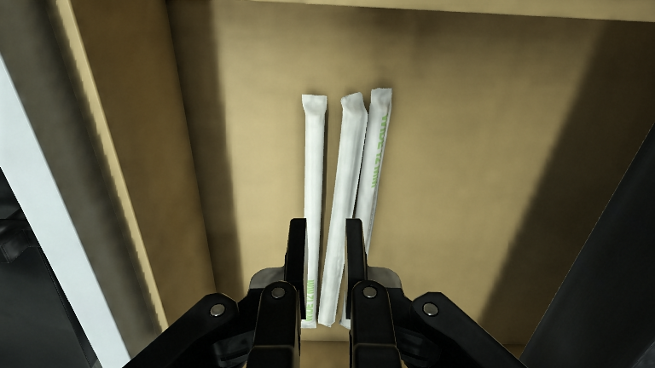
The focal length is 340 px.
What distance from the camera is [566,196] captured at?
27.0 cm

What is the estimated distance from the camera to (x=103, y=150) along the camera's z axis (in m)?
0.153

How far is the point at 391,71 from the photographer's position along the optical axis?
218 mm

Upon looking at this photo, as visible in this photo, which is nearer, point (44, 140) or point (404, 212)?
point (44, 140)

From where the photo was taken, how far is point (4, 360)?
30.8 cm

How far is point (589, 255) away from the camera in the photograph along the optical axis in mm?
141

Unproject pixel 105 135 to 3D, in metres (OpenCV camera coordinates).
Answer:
(-0.097, -0.021, 0.149)

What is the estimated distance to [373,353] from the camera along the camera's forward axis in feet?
0.289

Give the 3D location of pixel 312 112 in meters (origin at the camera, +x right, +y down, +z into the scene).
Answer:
(-0.010, -0.046, 0.221)

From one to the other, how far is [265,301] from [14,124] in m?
0.109

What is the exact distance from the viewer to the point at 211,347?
0.105 m

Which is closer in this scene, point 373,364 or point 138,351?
point 373,364

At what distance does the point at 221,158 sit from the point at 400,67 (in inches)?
5.46

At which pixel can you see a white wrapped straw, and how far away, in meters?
[366,204], 0.257 meters

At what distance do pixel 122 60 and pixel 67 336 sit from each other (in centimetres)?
26.4

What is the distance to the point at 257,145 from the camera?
0.800 ft

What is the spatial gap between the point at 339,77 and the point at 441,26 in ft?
0.221

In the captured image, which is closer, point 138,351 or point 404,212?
point 138,351
